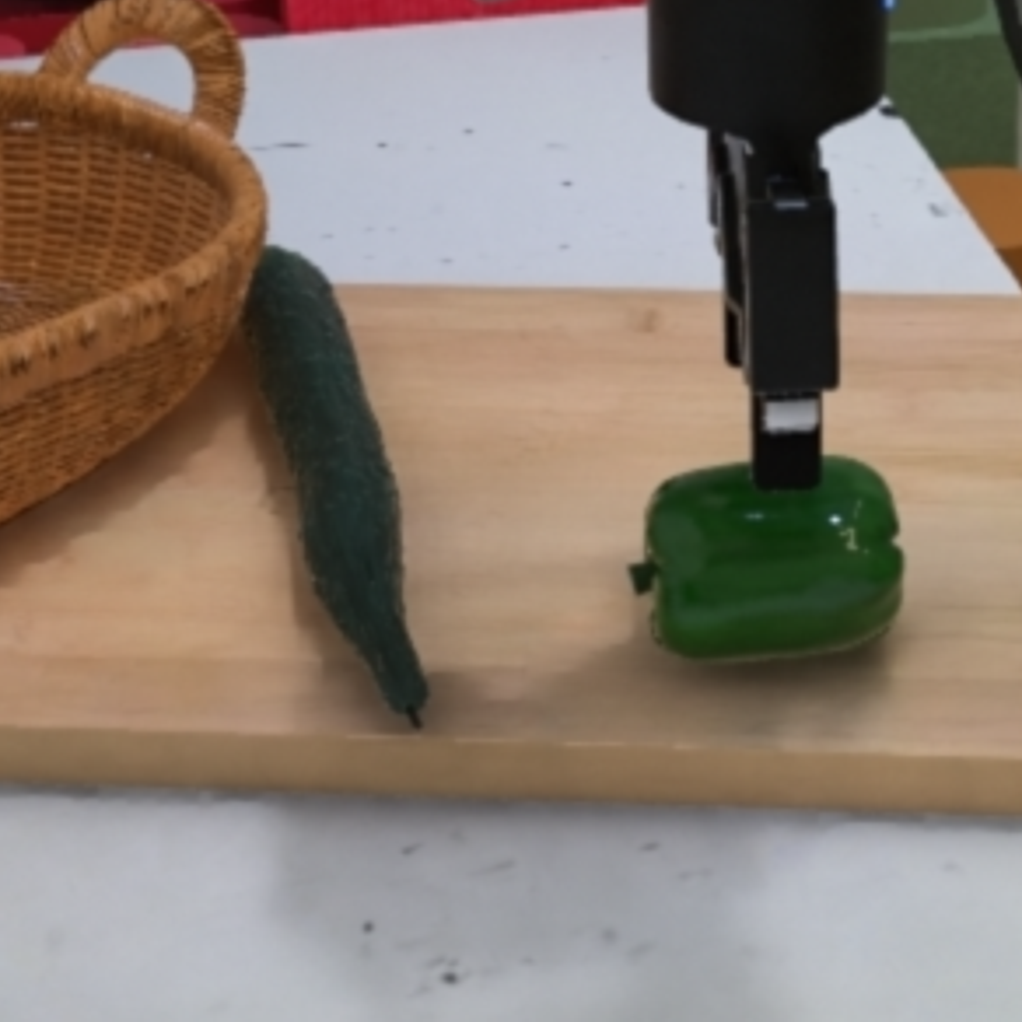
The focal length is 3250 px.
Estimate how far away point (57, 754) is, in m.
1.053
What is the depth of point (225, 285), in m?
1.210
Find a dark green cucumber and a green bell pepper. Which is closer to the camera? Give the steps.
Dark green cucumber: at (330, 390), depth ≈ 119.3 cm
Green bell pepper: at (796, 565), depth ≈ 104.2 cm
Depths: 104.2 < 119.3
Closer: green bell pepper
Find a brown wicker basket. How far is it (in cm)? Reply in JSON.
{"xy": [78, 243], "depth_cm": 135.6}
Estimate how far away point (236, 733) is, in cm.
104.4
